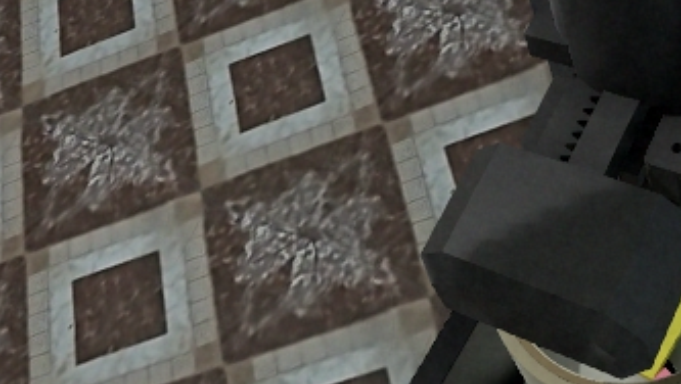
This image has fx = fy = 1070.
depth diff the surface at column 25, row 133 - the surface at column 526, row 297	36.5 inches
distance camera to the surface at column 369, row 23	43.3 inches
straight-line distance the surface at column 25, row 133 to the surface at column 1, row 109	2.2 inches
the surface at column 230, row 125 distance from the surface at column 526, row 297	33.9 inches
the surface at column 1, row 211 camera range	44.8 inches
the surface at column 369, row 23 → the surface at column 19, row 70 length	16.5 inches
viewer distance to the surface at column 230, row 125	43.1 inches
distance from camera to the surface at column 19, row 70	48.6 inches
